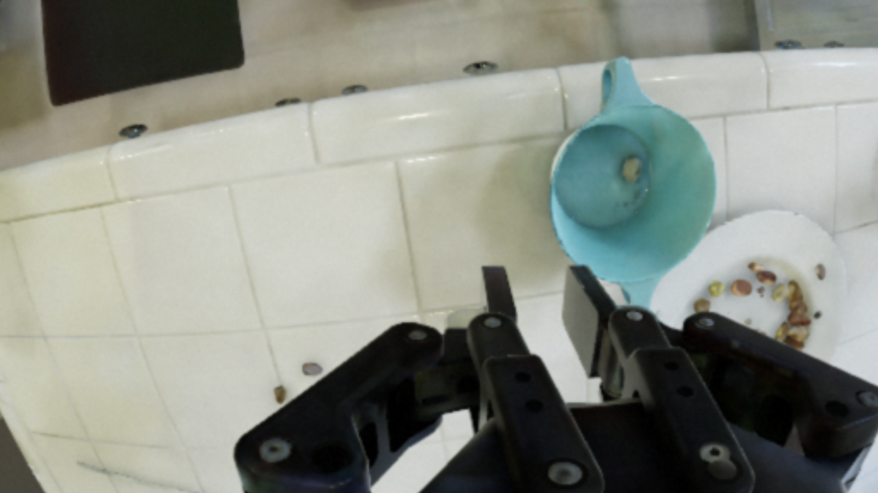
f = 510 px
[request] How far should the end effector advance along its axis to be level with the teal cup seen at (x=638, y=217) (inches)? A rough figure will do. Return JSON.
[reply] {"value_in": 6}
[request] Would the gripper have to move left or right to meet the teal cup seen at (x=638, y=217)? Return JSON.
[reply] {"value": "right"}
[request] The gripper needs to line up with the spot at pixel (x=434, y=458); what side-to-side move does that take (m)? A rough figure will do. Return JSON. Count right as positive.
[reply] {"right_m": -0.03}
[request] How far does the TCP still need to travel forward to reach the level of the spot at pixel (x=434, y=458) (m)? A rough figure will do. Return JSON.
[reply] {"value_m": 0.15}
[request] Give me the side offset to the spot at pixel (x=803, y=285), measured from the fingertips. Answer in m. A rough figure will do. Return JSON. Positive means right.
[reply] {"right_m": 0.25}
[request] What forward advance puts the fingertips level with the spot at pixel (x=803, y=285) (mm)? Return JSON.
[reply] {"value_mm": 140}
